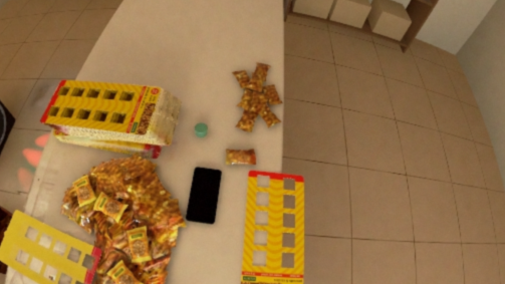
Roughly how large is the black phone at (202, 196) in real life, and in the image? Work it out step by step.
Real size ≈ 15.3 cm
Opposite edges: (199, 222), (207, 168)
Size in pixels = √((207 − 199)² + (222 − 168)²) = 55 px
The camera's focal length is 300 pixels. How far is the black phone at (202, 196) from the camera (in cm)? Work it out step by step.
Distance from the camera = focal length × real size / size in pixels = 300 × 15.3 / 55 = 83.5 cm
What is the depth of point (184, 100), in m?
0.913
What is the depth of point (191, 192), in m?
0.781
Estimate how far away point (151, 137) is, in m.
0.734
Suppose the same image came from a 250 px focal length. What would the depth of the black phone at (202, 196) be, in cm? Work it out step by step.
Distance from the camera = focal length × real size / size in pixels = 250 × 15.3 / 55 = 69.5 cm
